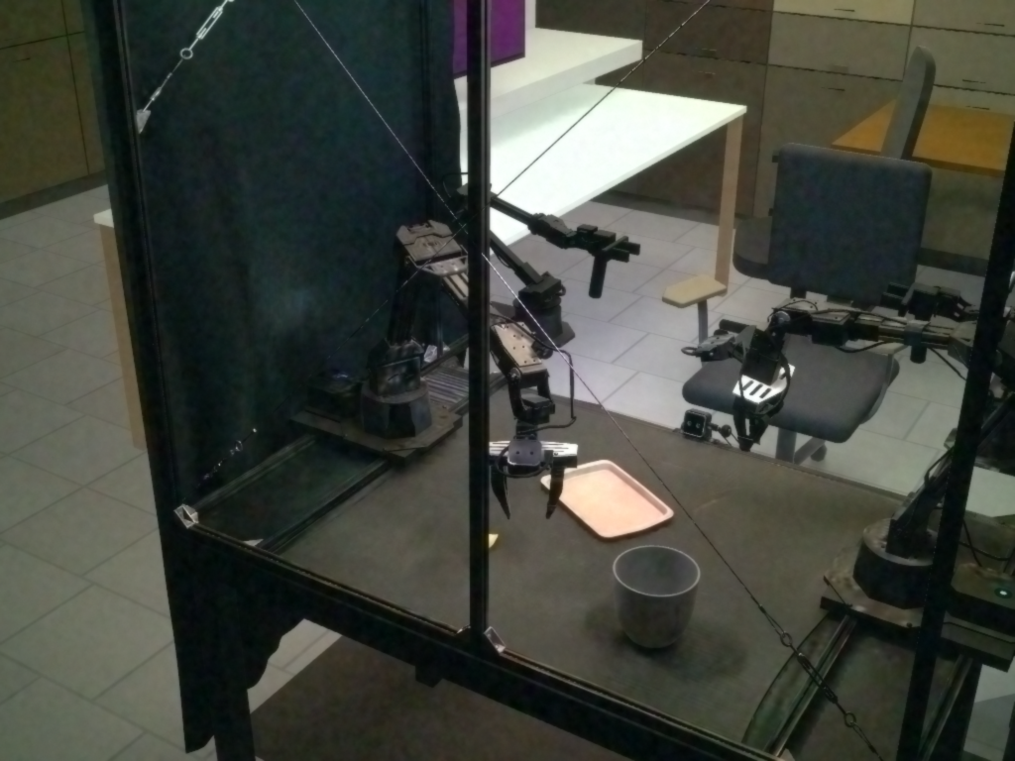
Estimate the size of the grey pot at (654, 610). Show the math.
Actual size ≈ 14.7 cm
Edges: (656, 546), (656, 647)
Apparent size = 647 - 546 = 101 px
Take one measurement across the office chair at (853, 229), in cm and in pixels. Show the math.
Actual size ≈ 41.5 cm
Edges: (772, 217), (921, 240)
Apparent size = √((921 - 772)² + (240 - 217)²) = 151 px
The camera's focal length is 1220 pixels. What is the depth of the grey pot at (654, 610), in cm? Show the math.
Depth = focal length · actual size / apparent size = 1220 · 14.7 / 101 = 177.6 cm
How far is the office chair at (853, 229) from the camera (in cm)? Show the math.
Depth = focal length · actual size / apparent size = 1220 · 41.5 / 151 = 335.3 cm
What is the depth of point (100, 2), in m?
1.680
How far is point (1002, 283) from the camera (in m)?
1.158
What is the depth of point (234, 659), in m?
2.146
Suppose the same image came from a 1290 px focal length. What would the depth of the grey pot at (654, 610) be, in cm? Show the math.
Depth = focal length · actual size / apparent size = 1290 · 14.7 / 101 = 187.8 cm
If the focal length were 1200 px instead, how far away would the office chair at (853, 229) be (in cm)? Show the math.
Depth = focal length · actual size / apparent size = 1200 · 41.5 / 151 = 329.8 cm
